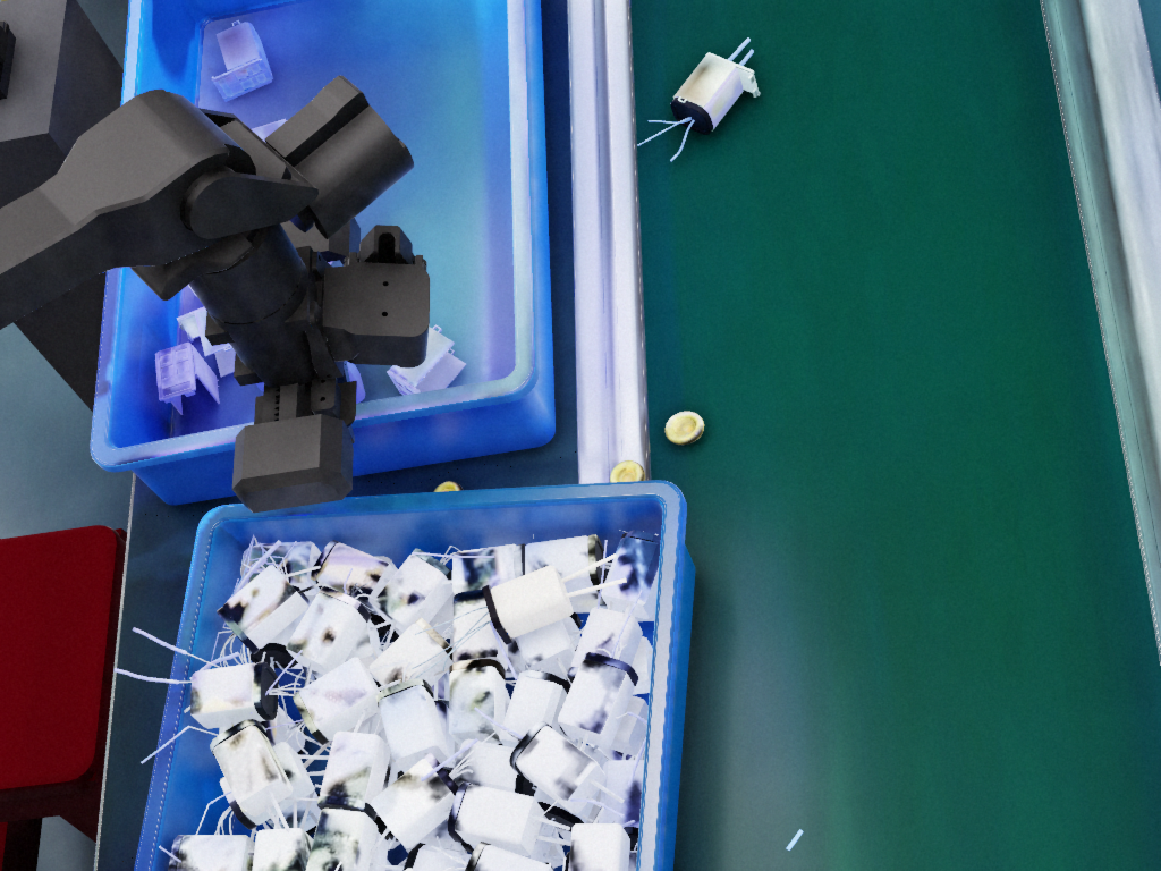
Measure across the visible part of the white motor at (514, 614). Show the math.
Physical span ~ 3.0 cm
Edges: (502, 584), (522, 633)
Span in the image = sqrt((522 - 502)**2 + (633 - 584)**2) = 53 px
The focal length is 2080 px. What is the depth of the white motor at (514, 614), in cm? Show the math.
Depth = focal length * physical span / span in the image = 2080 * 3.0 / 53 = 117.7 cm
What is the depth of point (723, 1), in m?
1.42
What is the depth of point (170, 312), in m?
1.38
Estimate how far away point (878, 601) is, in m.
1.17
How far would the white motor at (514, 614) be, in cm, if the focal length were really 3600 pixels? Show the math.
Depth = focal length * physical span / span in the image = 3600 * 3.0 / 53 = 203.8 cm
